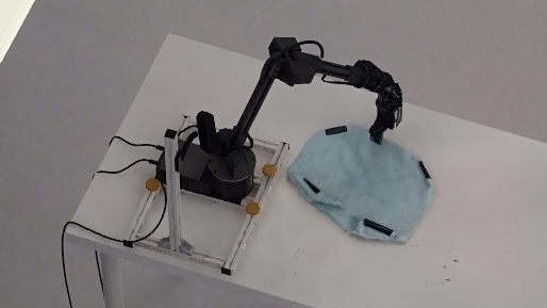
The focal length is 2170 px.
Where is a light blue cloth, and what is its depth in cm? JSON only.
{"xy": [335, 180], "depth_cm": 450.1}
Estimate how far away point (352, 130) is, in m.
4.578
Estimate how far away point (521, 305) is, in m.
4.334
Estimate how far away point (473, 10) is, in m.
5.779
